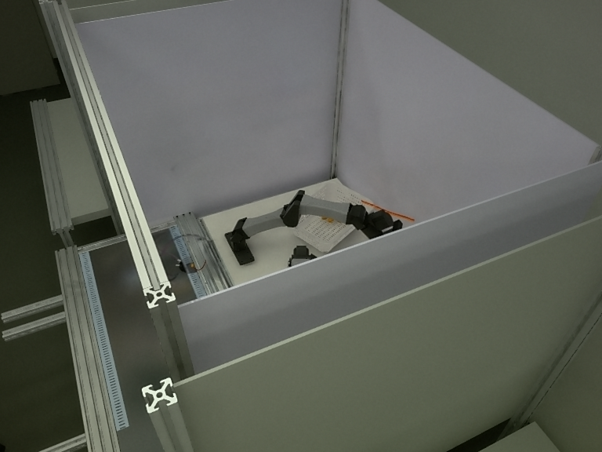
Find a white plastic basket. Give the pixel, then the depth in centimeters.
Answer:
(316, 239), 208.9 centimeters

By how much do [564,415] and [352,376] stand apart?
0.966 m

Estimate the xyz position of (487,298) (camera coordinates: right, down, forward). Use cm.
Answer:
(37.1, 14.4, 100.5)

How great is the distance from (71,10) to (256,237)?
111.0cm

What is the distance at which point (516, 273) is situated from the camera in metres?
0.988

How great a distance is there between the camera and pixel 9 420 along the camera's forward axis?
7.905 feet

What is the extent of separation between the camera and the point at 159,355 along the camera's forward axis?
1809 millimetres

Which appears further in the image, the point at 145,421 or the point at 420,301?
the point at 145,421

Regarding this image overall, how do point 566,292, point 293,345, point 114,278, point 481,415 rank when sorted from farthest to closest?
point 114,278 → point 481,415 → point 566,292 → point 293,345

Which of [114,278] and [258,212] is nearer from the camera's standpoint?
[114,278]

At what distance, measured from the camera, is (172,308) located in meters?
0.754

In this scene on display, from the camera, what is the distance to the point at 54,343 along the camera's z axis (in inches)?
107.02

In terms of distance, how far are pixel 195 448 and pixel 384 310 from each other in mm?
405

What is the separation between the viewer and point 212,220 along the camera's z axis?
2322mm

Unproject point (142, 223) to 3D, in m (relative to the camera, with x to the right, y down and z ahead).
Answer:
(-0.271, -0.005, 0.863)

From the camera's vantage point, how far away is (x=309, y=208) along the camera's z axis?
1888 mm

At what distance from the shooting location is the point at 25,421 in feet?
7.899

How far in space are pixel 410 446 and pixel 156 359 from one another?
916 millimetres
